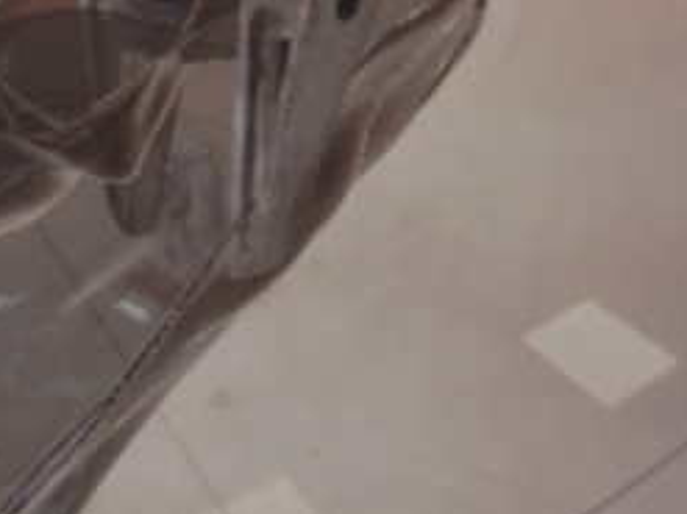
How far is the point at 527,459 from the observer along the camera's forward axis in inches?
16.74

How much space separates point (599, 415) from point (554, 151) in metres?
0.291

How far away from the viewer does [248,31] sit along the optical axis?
0.381 feet

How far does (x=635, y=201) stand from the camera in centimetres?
62.6

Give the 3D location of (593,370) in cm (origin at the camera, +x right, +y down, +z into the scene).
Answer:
(15.0, 7.5, 48.3)

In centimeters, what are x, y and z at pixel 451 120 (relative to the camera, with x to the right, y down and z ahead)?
(9.2, -13.2, 70.0)

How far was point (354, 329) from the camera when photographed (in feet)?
1.583

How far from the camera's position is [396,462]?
1.342 feet

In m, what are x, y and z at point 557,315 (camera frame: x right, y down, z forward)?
(0.138, 0.042, 0.517)

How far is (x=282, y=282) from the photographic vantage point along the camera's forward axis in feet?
1.668

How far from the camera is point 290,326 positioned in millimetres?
476

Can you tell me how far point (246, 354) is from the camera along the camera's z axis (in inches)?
17.80

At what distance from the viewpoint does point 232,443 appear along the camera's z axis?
40.0 centimetres

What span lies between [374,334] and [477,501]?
12.8cm

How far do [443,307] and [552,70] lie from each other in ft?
1.277

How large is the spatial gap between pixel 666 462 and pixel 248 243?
1.252ft

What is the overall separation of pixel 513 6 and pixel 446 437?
651mm

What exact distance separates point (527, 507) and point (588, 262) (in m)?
0.223
